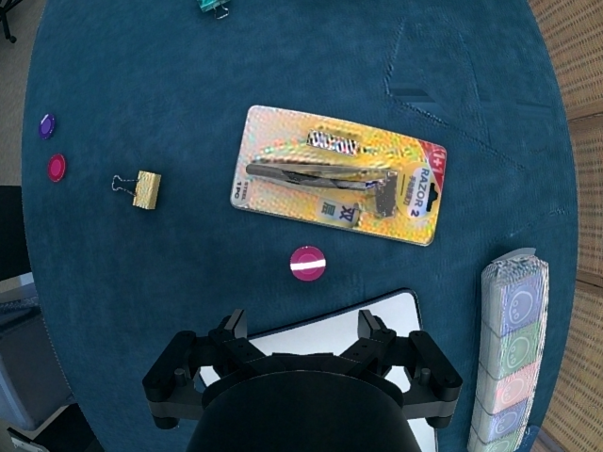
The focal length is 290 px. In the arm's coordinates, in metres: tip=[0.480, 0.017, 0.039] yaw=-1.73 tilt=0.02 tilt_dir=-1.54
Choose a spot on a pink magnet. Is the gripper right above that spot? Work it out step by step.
Pink magnet: at (314, 261)
Spot straight below the gripper: (301, 298)
Gap right in the picture: about 0.010 m
Gap up in the picture: about 0.036 m
Picture right, in the arm's axes = (cos(yaw), sin(yaw)) = (cos(-1.73), sin(-1.73)) = (-0.159, -0.987)
Picture up, in the arm's axes = (-sin(yaw), cos(yaw)) = (0.987, -0.159)
Move = gap right * picture right + gap up * picture up = 0.010 * (-0.159, -0.987) + 0.036 * (0.987, -0.159) = (0.034, -0.016) m
New position = tip + move = (0.480, 0.017) + (0.034, -0.016) = (0.514, 0.001) m
Distance to move = sqrt(0.034^2 + (-0.016)^2) = 0.038 m
Lined up (within 0.02 m)? 0.038 >= 0.02, so no
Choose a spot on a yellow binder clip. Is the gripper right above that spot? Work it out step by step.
Yellow binder clip: at (144, 187)
Spot straight below the gripper: (301, 298)
Gap right in the picture: about -0.140 m
Gap up in the picture: about 0.101 m
Picture right, in the arm's axes = (cos(yaw), sin(yaw)) = (cos(-1.73), sin(-1.73)) = (-0.159, -0.987)
Picture up, in the arm's axes = (-sin(yaw), cos(yaw)) = (0.987, -0.159)
Move = gap right * picture right + gap up * picture up = -0.140 * (-0.159, -0.987) + 0.101 * (0.987, -0.159) = (0.122, 0.122) m
New position = tip + move = (0.480, 0.017) + (0.122, 0.122) = (0.602, 0.139) m
Distance to move = sqrt(0.122^2 + 0.122^2) = 0.173 m
Lined up (within 0.02 m)? 0.173 >= 0.02, so no
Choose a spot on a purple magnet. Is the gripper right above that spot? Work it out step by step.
Purple magnet: at (48, 121)
Spot straight below the gripper: (301, 298)
Gap right in the picture: about -0.292 m
Gap up in the picture: about 0.188 m
Picture right, in the arm's axes = (cos(yaw), sin(yaw)) = (cos(-1.73), sin(-1.73)) = (-0.159, -0.987)
Picture up, in the arm's axes = (-sin(yaw), cos(yaw)) = (0.987, -0.159)
Move = gap right * picture right + gap up * picture up = -0.292 * (-0.159, -0.987) + 0.188 * (0.987, -0.159) = (0.232, 0.258) m
New position = tip + move = (0.480, 0.017) + (0.232, 0.258) = (0.712, 0.275) m
Distance to move = sqrt(0.232^2 + 0.258^2) = 0.347 m
Lined up (within 0.02 m)? 0.347 >= 0.02, so no
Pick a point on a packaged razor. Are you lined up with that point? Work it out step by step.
Packaged razor: at (283, 148)
Spot straight below the gripper: (301, 298)
Gap right in the picture: about -0.015 m
Gap up in the picture: about 0.131 m
Picture right, in the arm's axes = (cos(yaw), sin(yaw)) = (cos(-1.73), sin(-1.73)) = (-0.159, -0.987)
Picture up, in the arm's axes = (-sin(yaw), cos(yaw)) = (0.987, -0.159)
Move = gap right * picture right + gap up * picture up = -0.015 * (-0.159, -0.987) + 0.131 * (0.987, -0.159) = (0.132, -0.006) m
New position = tip + move = (0.480, 0.017) + (0.132, -0.006) = (0.612, 0.011) m
Distance to move = sqrt(0.132^2 + (-0.006)^2) = 0.132 m
Lined up (within 0.02 m)? 0.132 >= 0.02, so no
